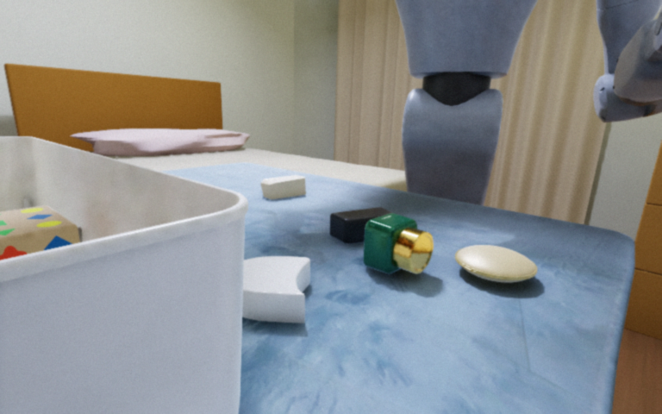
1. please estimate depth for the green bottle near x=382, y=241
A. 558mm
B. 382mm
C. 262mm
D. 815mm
C
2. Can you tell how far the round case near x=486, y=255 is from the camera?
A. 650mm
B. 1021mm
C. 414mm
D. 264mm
D
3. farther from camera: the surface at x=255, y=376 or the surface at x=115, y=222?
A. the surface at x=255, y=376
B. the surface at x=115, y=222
B
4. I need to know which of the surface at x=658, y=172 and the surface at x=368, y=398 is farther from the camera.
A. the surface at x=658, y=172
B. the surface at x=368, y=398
A
